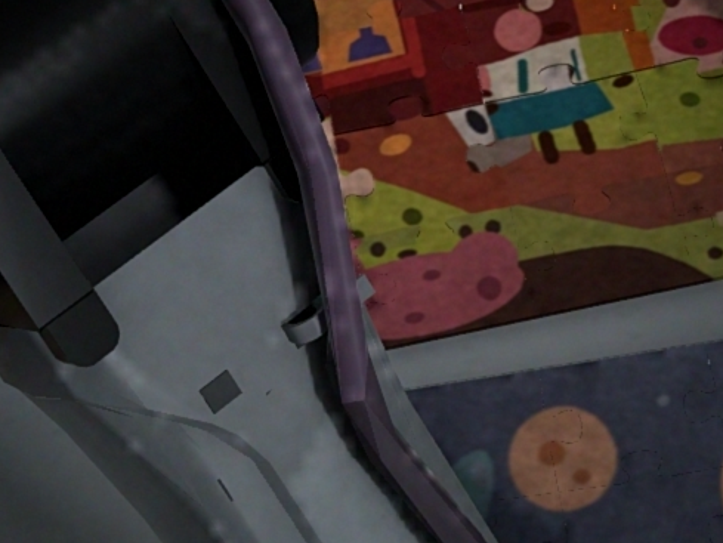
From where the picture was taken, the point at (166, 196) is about 52 centimetres away.
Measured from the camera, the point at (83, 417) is 51 centimetres away.
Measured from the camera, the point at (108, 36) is 49 centimetres away.
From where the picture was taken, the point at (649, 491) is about 83 centimetres away.
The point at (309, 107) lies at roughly 49 centimetres from the camera.
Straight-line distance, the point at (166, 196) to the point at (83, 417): 5 centimetres.
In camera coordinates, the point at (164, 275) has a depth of 50 centimetres.
